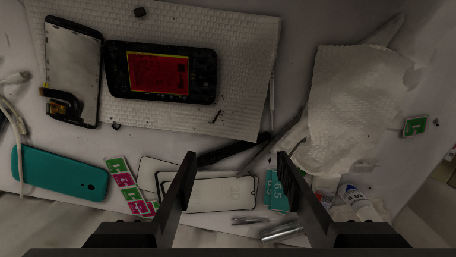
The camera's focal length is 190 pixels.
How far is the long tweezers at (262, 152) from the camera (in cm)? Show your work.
Actual span: about 13.8 cm
Edges: (238, 178), (301, 111)
Span in the image = sqrt((301 - 238)^2 + (178 - 111)^2) = 92 px
Distance = focal length * actual span / span in the image = 190 * 13.8 / 92 = 28.5 cm
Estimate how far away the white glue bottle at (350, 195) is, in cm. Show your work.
Actual span: about 4.6 cm
Edges: (340, 185), (362, 207)
Span in the image = sqrt((362 - 340)^2 + (207 - 185)^2) = 31 px
Distance = focal length * actual span / span in the image = 190 * 4.6 / 31 = 28.2 cm
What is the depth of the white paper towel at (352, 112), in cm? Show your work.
Actual span: about 18.9 cm
Edges: (338, 173), (369, 44)
Span in the image = sqrt((369 - 338)^2 + (173 - 44)^2) = 133 px
Distance = focal length * actual span / span in the image = 190 * 18.9 / 133 = 27.0 cm
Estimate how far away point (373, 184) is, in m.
0.319
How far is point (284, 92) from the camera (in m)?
0.260
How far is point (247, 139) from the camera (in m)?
0.275
